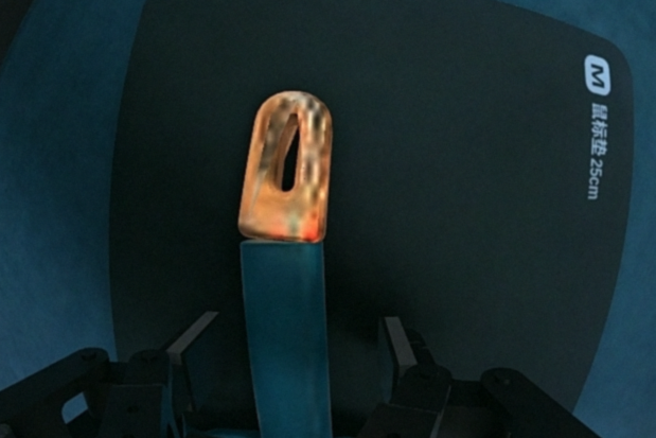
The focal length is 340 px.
[INFO] point <35, 256> L/R of the gripper: left
[INFO] point <244, 387> horizontal side vs hand: left
[INFO] Up/down to aim the fingers at point <35, 256> (camera frame): up
[INFO] point <244, 387> distance along gripper axis (meters): 0.013
[INFO] remaining stroke from the gripper tips to point <35, 256> (meters): 0.016
